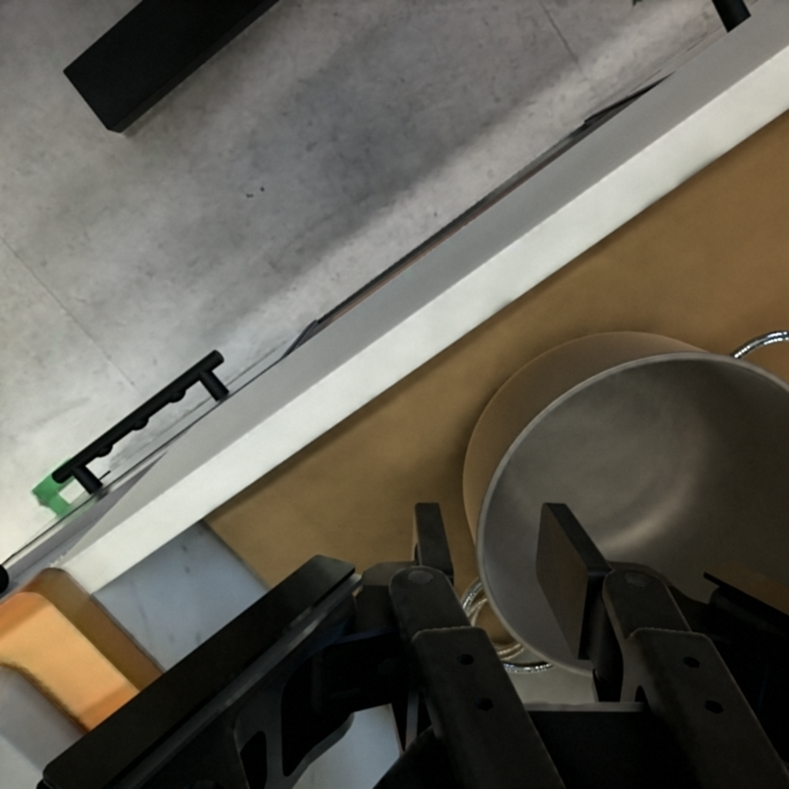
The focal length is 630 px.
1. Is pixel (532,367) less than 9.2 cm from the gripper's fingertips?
yes
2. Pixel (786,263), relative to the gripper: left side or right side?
For pixel (786,263), it's right.
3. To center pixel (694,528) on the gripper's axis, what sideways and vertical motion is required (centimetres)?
Move 9.9 cm right and 3.8 cm down.
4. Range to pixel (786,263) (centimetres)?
Maybe 23.7 cm.
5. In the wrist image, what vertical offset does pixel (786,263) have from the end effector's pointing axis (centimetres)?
You need 6.7 cm up.
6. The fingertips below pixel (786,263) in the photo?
Yes.
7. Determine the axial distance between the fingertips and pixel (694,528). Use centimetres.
7.9 cm along the approach axis.
